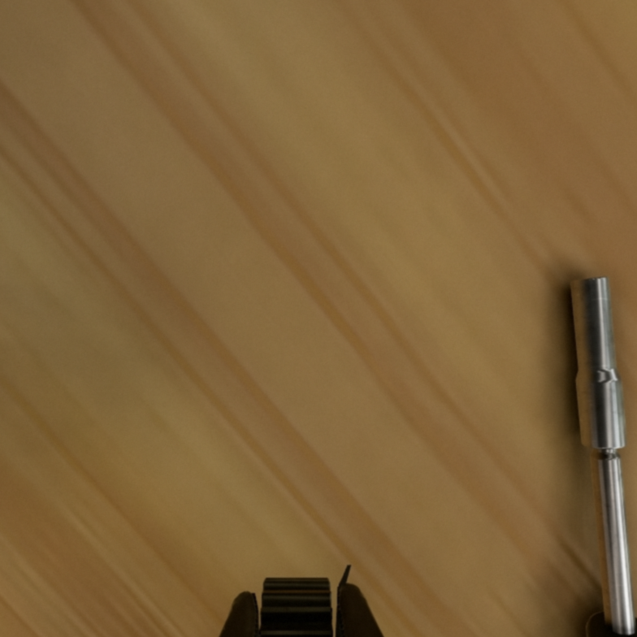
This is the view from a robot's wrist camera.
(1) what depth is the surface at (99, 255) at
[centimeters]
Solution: Approx. 14.4 cm
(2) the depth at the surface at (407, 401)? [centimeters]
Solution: Approx. 14.9 cm
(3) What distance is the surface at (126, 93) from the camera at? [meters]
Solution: Approx. 0.143 m
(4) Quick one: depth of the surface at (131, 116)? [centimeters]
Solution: Approx. 14.3 cm
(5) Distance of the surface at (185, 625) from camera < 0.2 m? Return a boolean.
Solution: True
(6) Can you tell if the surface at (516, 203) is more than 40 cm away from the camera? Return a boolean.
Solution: False
